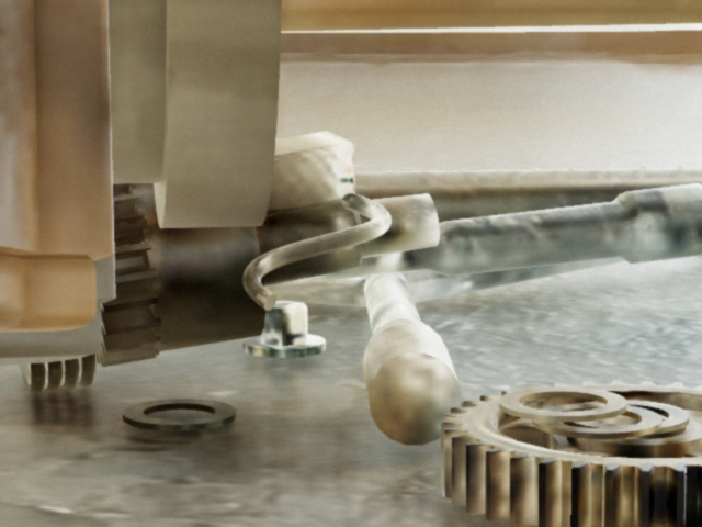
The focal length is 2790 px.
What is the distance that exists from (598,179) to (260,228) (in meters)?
0.125

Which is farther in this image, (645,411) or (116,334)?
(116,334)

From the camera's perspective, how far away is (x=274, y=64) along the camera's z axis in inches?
12.84

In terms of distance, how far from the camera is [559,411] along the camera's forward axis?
476mm

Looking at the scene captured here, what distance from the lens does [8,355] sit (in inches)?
15.47

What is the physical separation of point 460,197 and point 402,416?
0.155m

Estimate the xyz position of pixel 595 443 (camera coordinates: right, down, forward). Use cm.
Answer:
(4.1, 3.0, 46.9)

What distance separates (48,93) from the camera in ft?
0.994

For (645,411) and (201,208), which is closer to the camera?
(201,208)

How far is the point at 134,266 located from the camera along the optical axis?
55.7cm

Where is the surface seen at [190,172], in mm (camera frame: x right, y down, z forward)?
(-20, -11, 340)

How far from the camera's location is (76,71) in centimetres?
30.4

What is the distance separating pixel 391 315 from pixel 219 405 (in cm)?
4.9

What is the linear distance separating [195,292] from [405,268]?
86mm

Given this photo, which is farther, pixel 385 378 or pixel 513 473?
pixel 385 378

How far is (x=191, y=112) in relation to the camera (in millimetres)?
330

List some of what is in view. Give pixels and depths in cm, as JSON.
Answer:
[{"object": "small steel washer", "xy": [513, 408], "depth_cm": 47.1}, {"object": "dark washer", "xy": [138, 417], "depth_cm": 53.4}, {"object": "washers", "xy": [601, 432], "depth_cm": 46.1}, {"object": "silver socket bar", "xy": [404, 370], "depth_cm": 51.0}]

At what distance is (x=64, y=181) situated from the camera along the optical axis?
0.994 feet
